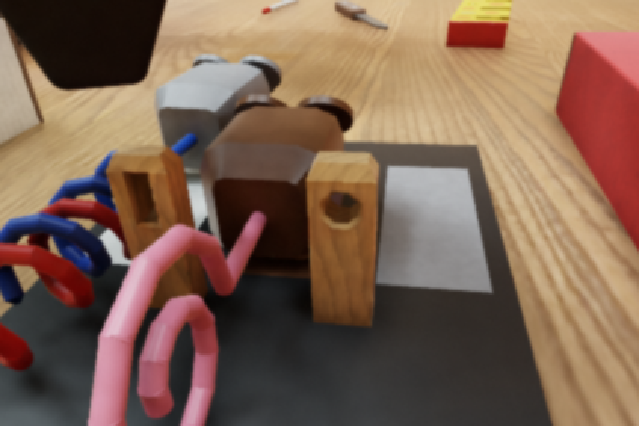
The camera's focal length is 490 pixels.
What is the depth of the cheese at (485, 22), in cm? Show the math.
Actual size ~ 4.8 cm
Edge pixels: (448, 22), (508, 22)
Apparent size = 508 - 448 = 60 px
Distance from the camera = focal length * actual size / apparent size = 490 * 4.8 / 60 = 39.2 cm
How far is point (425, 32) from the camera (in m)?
0.480
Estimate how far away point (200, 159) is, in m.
0.204
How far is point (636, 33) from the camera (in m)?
0.248
